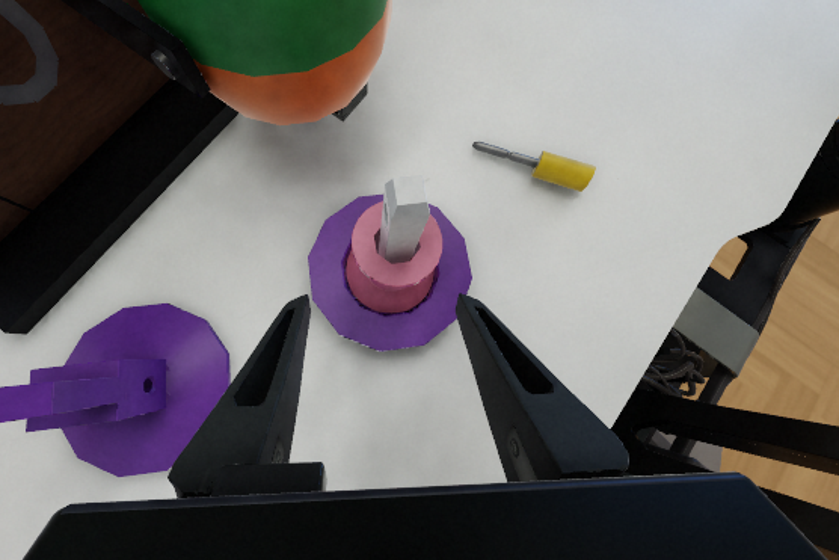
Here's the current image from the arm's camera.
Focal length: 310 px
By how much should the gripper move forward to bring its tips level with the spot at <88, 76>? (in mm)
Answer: 133 mm forward.
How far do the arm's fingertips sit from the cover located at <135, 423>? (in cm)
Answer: 16.2 cm away.
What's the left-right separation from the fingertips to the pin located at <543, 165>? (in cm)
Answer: From here, 11.7 cm to the right.
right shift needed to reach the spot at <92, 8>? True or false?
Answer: False
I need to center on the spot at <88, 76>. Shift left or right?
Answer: Left, as far as I can tell.
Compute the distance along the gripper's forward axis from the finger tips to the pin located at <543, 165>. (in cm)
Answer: It's 12.1 cm.
